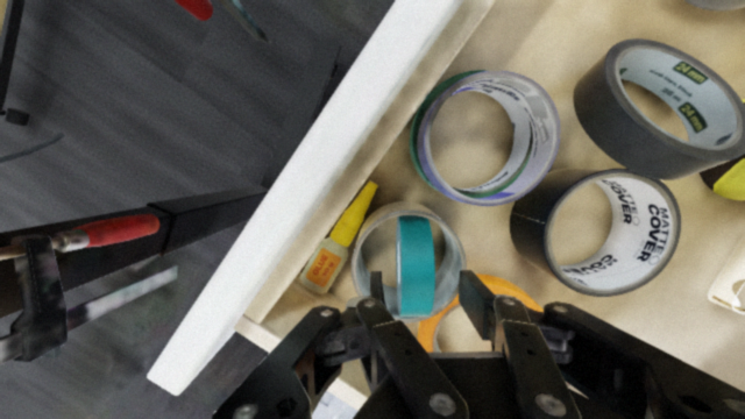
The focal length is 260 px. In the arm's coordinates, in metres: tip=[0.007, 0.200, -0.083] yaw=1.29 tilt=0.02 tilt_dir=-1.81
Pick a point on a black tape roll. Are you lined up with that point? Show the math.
Black tape roll: at (638, 227)
Going straight down, the gripper lands at: (418, 275)
Error right in the image ≈ 0.167 m
Error up in the image ≈ 0.025 m
Image right, in the arm's axes = (cos(yaw), sin(yaw)) = (cos(1.29), sin(1.29)) = (0.277, 0.961)
Image up, in the arm's axes = (-sin(yaw), cos(yaw)) = (-0.961, 0.277)
Move = error right × image right + error up × image up = 0.167 × (0.277, 0.961) + 0.025 × (-0.961, 0.277) = (0.022, 0.167) m
Target = tip + move = (0.007, 0.200) + (0.022, 0.167) = (0.029, 0.367) m
Length of the move = √(0.022² + 0.167²) = 0.168 m
Lined up (within 0.02 m)? 0.168 ≥ 0.02, so no
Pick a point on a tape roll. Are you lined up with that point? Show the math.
Tape roll: at (545, 149)
Going straight down, the gripper lands at: (418, 275)
Error right in the image ≈ 0.082 m
Error up in the image ≈ 0.082 m
Image right, in the arm's axes = (cos(yaw), sin(yaw)) = (cos(1.29), sin(1.29)) = (0.277, 0.961)
Image up, in the arm's axes = (-sin(yaw), cos(yaw)) = (-0.961, 0.277)
Move = error right × image right + error up × image up = 0.082 × (0.277, 0.961) + 0.082 × (-0.961, 0.277) = (-0.056, 0.102) m
Target = tip + move = (0.007, 0.200) + (-0.056, 0.102) = (-0.049, 0.302) m
Length of the move = √((-0.056)² + 0.102²) = 0.116 m
Lined up (within 0.02 m)? 0.116 ≥ 0.02, so no
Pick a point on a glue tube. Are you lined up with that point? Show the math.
Glue tube: at (317, 277)
Going straight down, the gripper lands at: (418, 275)
Error right in the image ≈ -0.079 m
Error up in the image ≈ -0.016 m
Image right, in the arm's axes = (cos(yaw), sin(yaw)) = (cos(1.29), sin(1.29)) = (0.277, 0.961)
Image up, in the arm's axes = (-sin(yaw), cos(yaw)) = (-0.961, 0.277)
Move = error right × image right + error up × image up = -0.079 × (0.277, 0.961) + (-0.016) × (-0.961, 0.277) = (-0.007, -0.080) m
Target = tip + move = (0.007, 0.200) + (-0.007, -0.080) = (0.000, 0.120) m
Length of the move = √((-0.007)² + (-0.080)²) = 0.080 m
Lined up (within 0.02 m)? 0.080 ≥ 0.02, so no
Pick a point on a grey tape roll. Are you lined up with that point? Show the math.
Grey tape roll: at (622, 141)
Going straight down, the gripper lands at: (418, 275)
Error right in the image ≈ 0.120 m
Error up in the image ≈ 0.086 m
Image right, in the arm's axes = (cos(yaw), sin(yaw)) = (cos(1.29), sin(1.29)) = (0.277, 0.961)
Image up, in the arm's axes = (-sin(yaw), cos(yaw)) = (-0.961, 0.277)
Move = error right × image right + error up × image up = 0.120 × (0.277, 0.961) + 0.086 × (-0.961, 0.277) = (-0.049, 0.139) m
Target = tip + move = (0.007, 0.200) + (-0.049, 0.139) = (-0.042, 0.339) m
Length of the move = √((-0.049)² + 0.139²) = 0.147 m
Lined up (within 0.02 m)? 0.147 ≥ 0.02, so no
